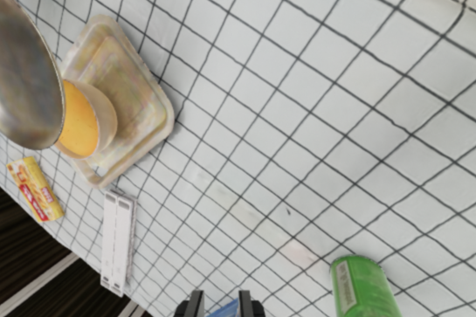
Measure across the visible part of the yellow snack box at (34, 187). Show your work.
True size ~ 14.6 cm
Opposite edges: (18, 159), (53, 219)
Size in the image = sqrt((53 - 18)**2 + (219 - 159)**2) = 69 px
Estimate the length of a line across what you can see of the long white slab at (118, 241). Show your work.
True size ~ 6.7 cm
Opposite edges: (102, 240), (134, 243)
Size in the image = sqrt((134 - 102)**2 + (243 - 240)**2) = 32 px
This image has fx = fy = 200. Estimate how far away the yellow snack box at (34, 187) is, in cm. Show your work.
Distance from the camera = focal length * true size / size in the image = 200 * 14.6 / 69 = 42.3 cm
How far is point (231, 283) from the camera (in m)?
0.35
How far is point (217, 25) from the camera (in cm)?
23.5
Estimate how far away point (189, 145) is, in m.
0.30
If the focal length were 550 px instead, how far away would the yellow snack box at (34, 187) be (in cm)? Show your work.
Distance from the camera = focal length * true size / size in the image = 550 * 14.6 / 69 = 116.4 cm
